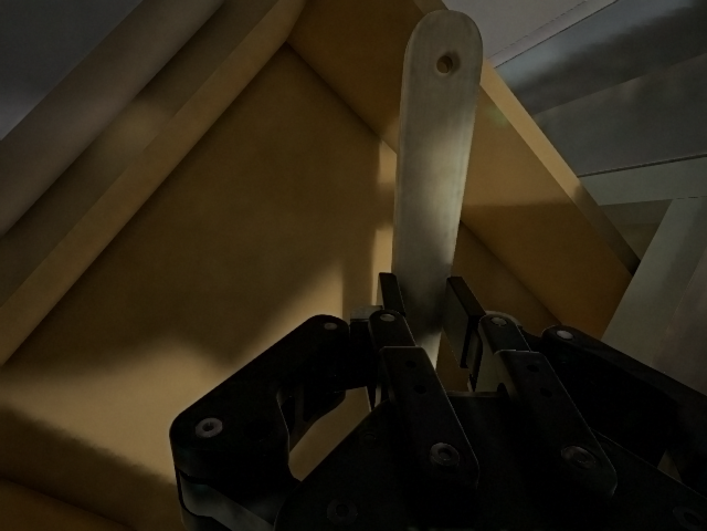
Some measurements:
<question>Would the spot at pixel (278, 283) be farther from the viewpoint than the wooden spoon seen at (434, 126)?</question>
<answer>yes</answer>
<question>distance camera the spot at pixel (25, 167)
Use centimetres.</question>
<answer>About 9.9 centimetres from the camera.</answer>
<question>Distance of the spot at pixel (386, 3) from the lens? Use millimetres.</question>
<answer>About 178 millimetres.</answer>
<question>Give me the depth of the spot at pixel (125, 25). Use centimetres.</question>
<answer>Depth: 9.1 centimetres.</answer>
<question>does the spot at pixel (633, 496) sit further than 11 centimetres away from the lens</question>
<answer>no</answer>
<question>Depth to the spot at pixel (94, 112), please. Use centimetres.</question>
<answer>Estimated at 11.0 centimetres.</answer>
